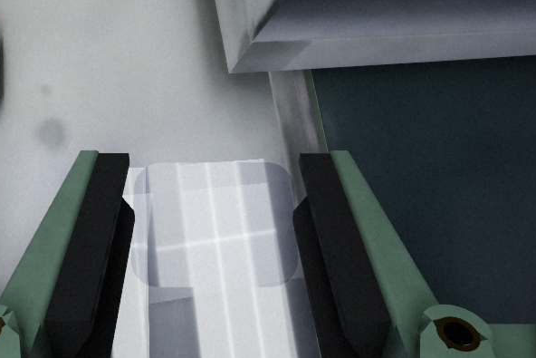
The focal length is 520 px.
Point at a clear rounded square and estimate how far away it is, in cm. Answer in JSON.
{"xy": [188, 243], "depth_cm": 13.6}
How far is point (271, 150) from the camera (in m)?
0.18
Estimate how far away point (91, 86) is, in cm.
17.5
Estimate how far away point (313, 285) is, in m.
0.11
